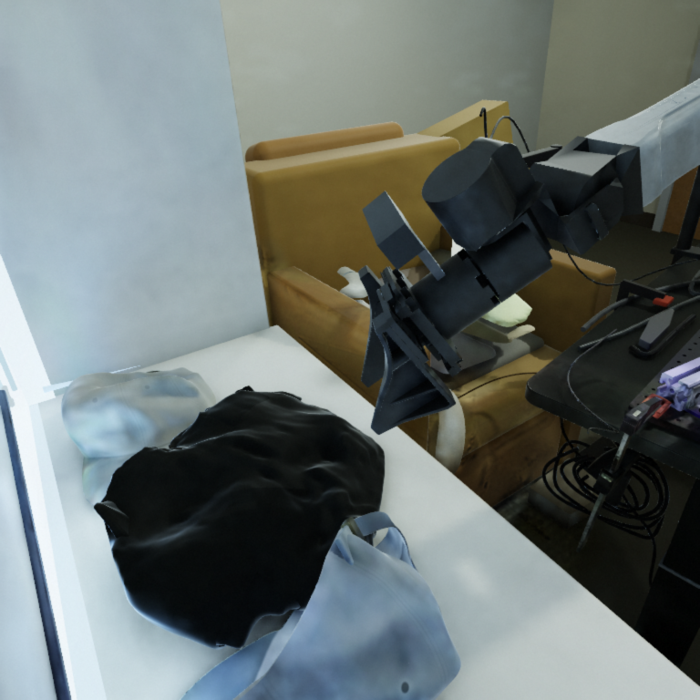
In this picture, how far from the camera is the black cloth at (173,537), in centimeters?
Close to 46.1 centimetres.
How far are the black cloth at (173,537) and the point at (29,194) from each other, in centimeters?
Roughly 48.8 centimetres.
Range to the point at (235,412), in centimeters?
Close to 62.0 centimetres.
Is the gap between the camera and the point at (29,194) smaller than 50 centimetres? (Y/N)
N
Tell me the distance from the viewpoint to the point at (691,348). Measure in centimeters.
Close to 84.6 centimetres.
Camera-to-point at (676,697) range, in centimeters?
39.0 centimetres from the camera.
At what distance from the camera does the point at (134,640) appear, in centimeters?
Somewhere near 45.1 centimetres.
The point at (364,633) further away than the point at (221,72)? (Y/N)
N
